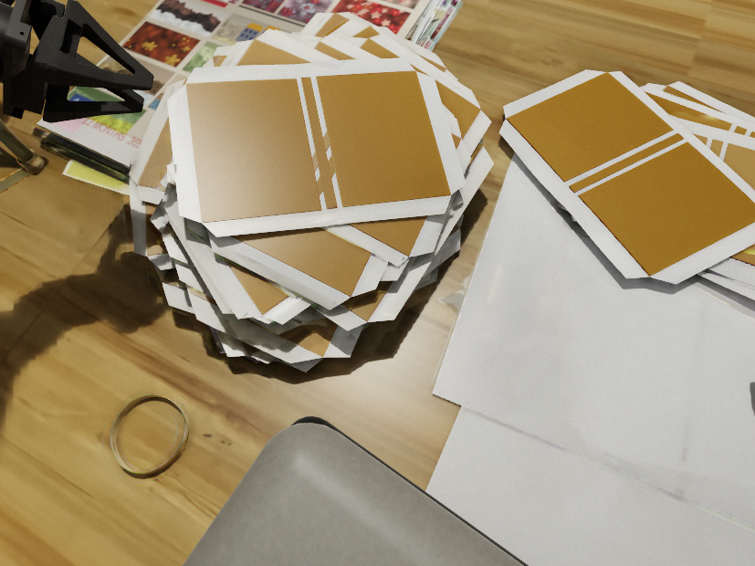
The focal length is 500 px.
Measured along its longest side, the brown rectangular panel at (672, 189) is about 29.0 cm.
